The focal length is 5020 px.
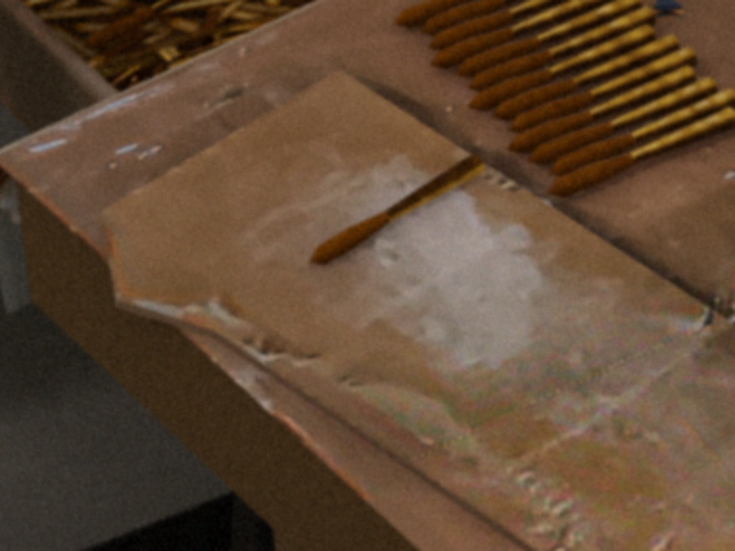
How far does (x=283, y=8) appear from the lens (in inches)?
72.46

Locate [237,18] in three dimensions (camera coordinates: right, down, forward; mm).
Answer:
(-48, -94, 1842)

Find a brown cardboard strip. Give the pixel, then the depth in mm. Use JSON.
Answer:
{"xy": [707, 484], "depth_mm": 1411}

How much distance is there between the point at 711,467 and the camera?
4.648ft

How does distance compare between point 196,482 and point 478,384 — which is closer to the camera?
point 478,384

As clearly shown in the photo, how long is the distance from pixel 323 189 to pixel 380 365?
0.082m

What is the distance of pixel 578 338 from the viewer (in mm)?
1461

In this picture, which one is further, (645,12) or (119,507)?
(119,507)

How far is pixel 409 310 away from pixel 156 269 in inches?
3.09

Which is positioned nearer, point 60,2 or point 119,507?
point 60,2

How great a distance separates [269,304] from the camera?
147.9cm

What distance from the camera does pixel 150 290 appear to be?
1.487m

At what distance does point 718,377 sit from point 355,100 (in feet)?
0.555

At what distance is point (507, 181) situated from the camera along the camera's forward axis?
1516 mm

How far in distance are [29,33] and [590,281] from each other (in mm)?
387

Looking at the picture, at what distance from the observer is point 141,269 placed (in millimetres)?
1494

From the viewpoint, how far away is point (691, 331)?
1461 millimetres

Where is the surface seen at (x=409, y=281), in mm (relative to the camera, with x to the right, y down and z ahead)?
(12, 2, 1484)
